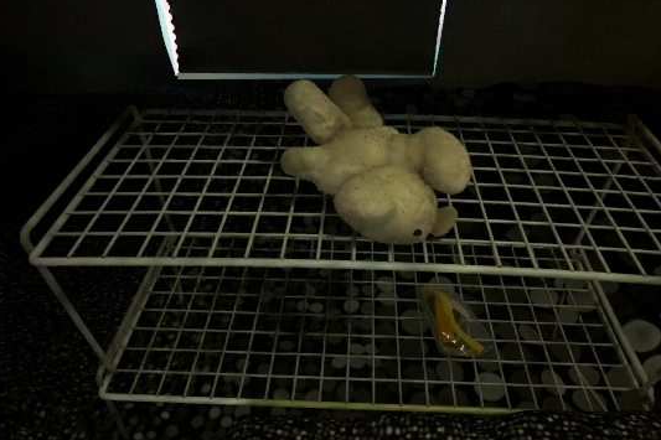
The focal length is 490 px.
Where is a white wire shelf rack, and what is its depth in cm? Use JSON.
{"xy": [241, 402], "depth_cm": 48.6}
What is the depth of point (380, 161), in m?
0.382
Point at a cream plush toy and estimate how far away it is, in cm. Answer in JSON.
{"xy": [372, 181], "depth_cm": 35.7}
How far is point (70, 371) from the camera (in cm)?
64.9
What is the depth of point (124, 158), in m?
1.037
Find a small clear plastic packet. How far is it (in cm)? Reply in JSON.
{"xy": [452, 322], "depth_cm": 47.5}
